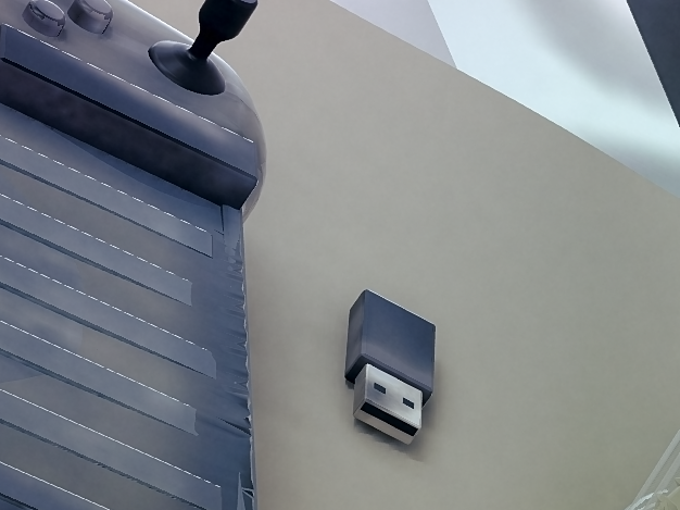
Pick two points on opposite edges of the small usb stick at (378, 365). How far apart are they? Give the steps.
Actual size ~ 1.7 cm
Opposite edges: (345, 363), (434, 370)
Apparent size = sqrt((434 - 345)**2 + (370 - 363)**2) = 89 px
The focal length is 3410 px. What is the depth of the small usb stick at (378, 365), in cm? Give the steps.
Distance = focal length * actual size / apparent size = 3410 * 1.7 / 89 = 65.1 cm
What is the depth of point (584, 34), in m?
1.613
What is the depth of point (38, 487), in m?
0.488
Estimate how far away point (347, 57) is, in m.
0.722
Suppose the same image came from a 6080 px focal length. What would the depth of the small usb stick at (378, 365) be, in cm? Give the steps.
Distance = focal length * actual size / apparent size = 6080 * 1.7 / 89 = 116.1 cm
